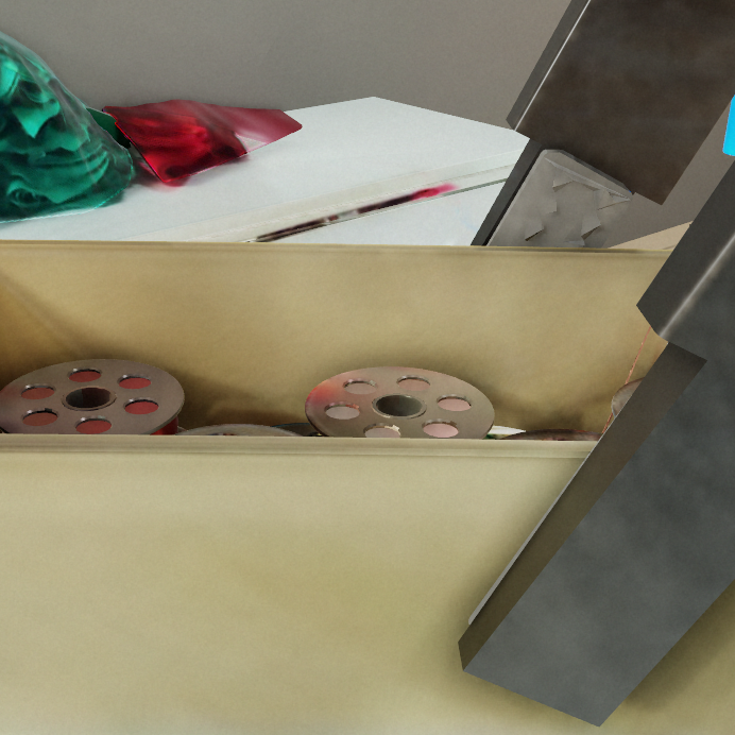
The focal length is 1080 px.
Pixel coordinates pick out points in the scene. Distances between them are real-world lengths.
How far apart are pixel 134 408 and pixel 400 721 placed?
56mm

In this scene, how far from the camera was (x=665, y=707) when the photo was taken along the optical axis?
0.397ft

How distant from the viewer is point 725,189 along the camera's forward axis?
90 mm

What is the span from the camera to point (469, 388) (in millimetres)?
154

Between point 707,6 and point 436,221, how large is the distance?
1480mm

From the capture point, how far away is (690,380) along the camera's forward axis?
0.302 ft

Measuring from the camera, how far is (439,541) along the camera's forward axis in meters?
0.110

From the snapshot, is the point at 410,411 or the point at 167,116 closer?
the point at 410,411

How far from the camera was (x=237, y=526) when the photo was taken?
10.8 centimetres

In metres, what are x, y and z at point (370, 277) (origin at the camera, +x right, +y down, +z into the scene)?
(0.000, -0.013, 0.160)

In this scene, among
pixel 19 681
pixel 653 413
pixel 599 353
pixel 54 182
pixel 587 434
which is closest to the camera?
pixel 653 413

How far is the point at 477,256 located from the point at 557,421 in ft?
0.097

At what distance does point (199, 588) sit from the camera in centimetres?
11.2

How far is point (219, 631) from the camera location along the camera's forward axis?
0.114 meters

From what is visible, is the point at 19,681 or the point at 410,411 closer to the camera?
the point at 19,681

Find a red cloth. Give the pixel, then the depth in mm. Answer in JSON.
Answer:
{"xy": [235, 134], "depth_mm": 1666}

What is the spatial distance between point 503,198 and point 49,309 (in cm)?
7.1

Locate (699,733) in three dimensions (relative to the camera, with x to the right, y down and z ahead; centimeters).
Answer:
(3.7, 4.1, 12.3)
